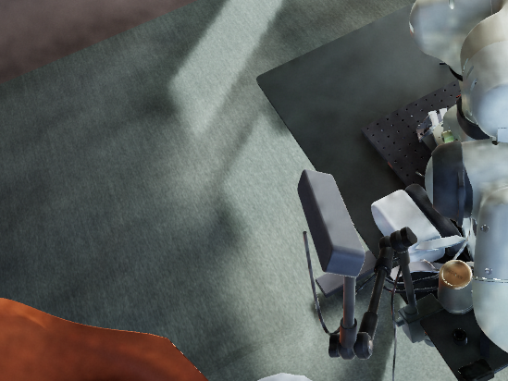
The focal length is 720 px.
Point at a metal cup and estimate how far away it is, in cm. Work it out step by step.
Location: (456, 271)
Edges: (455, 259), (455, 314)
Apparent span = 314 - 259 = 55 px
True span ≈ 9.5 cm
Distance from the camera = focal length × true span / apparent span = 720 × 9.5 / 55 = 124.4 cm
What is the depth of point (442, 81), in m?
1.675
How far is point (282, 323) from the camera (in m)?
2.303
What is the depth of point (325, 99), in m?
1.724
